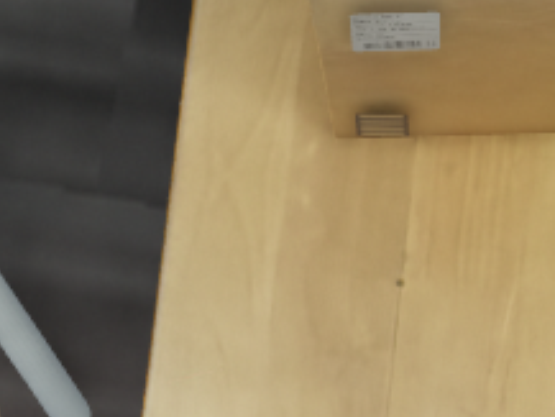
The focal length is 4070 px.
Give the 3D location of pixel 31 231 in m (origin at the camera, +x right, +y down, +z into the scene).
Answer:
(-0.210, 0.020, 3.478)

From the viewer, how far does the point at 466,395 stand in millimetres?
2525

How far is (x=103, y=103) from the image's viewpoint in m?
3.502

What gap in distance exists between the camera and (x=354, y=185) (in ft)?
8.413

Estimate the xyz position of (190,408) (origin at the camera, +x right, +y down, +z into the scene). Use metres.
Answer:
(-0.054, 0.124, 2.535)

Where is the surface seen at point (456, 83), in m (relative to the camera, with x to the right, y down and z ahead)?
(0.108, -0.076, 2.453)

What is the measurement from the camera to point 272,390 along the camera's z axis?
253.4 centimetres

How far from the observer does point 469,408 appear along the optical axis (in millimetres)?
2523

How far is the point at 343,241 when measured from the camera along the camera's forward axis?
255.5 cm

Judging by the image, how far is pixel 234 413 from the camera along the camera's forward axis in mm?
2532

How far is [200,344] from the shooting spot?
254.5cm

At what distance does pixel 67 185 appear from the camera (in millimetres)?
3486
